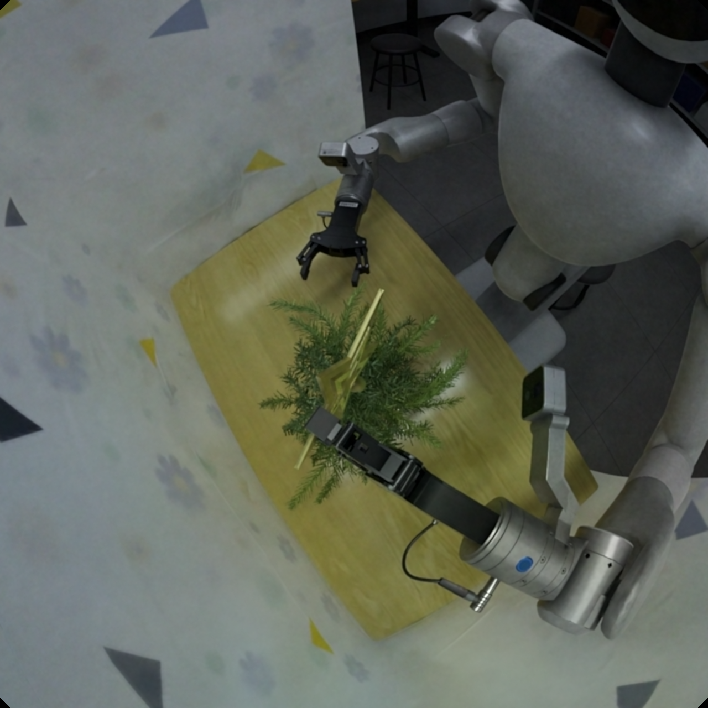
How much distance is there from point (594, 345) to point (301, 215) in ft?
4.74

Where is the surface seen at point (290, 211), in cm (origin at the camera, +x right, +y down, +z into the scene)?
(-16.6, -37.1, 82.0)

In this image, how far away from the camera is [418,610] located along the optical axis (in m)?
0.56

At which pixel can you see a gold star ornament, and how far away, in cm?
(336, 388), 22.8 cm

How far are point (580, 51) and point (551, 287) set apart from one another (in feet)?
1.37

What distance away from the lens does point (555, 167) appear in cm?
28.5

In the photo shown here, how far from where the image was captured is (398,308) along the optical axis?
28.51 inches

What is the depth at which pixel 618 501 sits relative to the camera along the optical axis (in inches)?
10.16

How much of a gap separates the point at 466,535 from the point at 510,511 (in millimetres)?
36

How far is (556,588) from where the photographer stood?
0.578 ft

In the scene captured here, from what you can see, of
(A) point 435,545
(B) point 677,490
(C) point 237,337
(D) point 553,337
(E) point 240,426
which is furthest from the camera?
(D) point 553,337

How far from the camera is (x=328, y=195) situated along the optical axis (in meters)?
0.82

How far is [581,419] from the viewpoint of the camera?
4.243 feet

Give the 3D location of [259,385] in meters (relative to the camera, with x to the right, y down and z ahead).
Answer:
(-0.205, 0.068, 0.714)

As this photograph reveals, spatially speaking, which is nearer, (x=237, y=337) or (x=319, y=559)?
(x=319, y=559)

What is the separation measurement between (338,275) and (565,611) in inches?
28.49

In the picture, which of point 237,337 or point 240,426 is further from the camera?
point 237,337

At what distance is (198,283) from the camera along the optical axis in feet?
2.61
